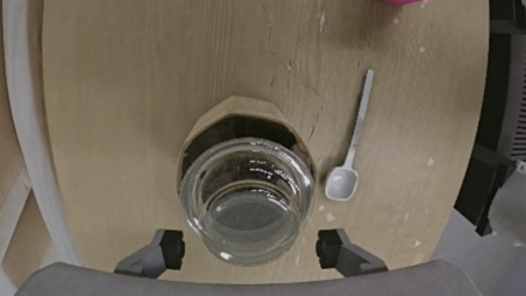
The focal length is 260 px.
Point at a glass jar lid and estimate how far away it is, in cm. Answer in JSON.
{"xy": [253, 210], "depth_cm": 14.4}
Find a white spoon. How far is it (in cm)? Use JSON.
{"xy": [338, 183], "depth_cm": 33.4}
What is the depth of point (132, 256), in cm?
11.1
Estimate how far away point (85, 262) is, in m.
0.382
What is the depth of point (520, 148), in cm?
43.4
